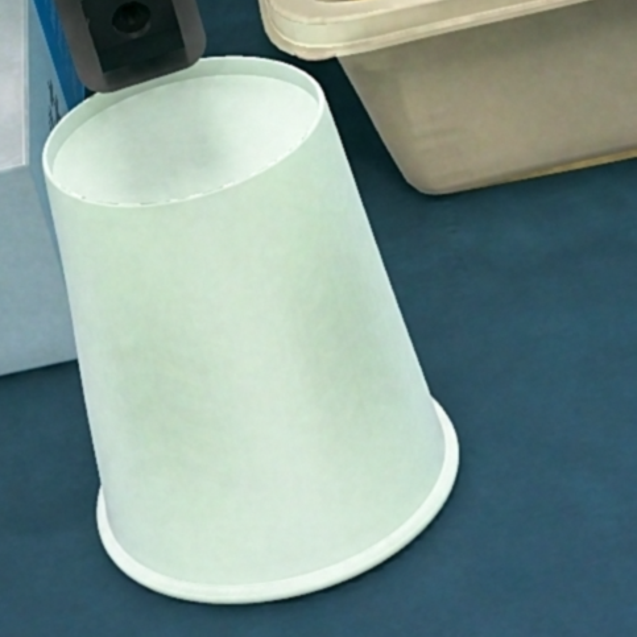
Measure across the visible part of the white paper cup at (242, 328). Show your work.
Physical size ≈ 6.1 cm
Edge pixels: (81, 382), (388, 281)
Size in pixels = √((388 − 81)² + (382 − 281)²) = 323 px
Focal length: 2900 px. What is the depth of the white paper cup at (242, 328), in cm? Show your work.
Distance from the camera = focal length × physical size / size in pixels = 2900 × 6.1 / 323 = 54.8 cm
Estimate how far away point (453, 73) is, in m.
0.633
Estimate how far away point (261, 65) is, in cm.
55.3
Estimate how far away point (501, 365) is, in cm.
60.0
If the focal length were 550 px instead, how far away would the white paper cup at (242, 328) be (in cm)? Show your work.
Distance from the camera = focal length × physical size / size in pixels = 550 × 6.1 / 323 = 10.4 cm
